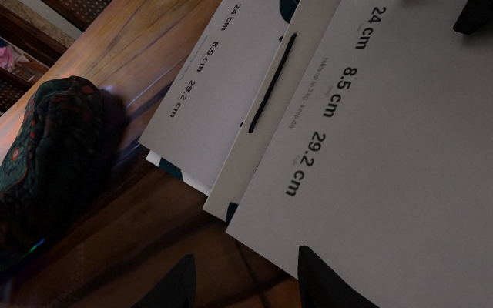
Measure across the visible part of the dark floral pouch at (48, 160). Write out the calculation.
Real span ≈ 24.5 cm
Endpoints: (11, 250), (83, 78)
Span in the image = √((83 - 11)² + (250 - 78)²) = 186 px
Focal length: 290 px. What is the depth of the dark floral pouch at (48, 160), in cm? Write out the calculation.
Depth = focal length × real span / span in the image = 290 × 24.5 / 186 = 38.2 cm
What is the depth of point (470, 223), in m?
0.137
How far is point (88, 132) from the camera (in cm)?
39.1
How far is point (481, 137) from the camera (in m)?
0.147
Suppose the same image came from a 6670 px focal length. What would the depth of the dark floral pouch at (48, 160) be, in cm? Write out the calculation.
Depth = focal length × real span / span in the image = 6670 × 24.5 / 186 = 878.6 cm
